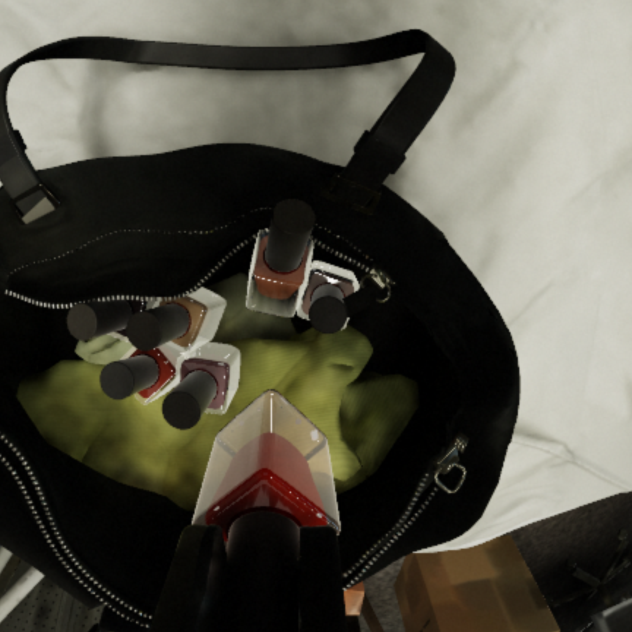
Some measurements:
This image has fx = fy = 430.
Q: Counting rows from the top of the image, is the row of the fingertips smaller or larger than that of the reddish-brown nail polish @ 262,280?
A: larger
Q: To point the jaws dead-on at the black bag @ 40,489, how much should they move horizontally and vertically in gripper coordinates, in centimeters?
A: left by 9.7 cm / down by 3.7 cm
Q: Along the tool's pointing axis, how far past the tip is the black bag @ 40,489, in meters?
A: 0.061 m
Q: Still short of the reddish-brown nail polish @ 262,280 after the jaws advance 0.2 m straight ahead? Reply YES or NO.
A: NO
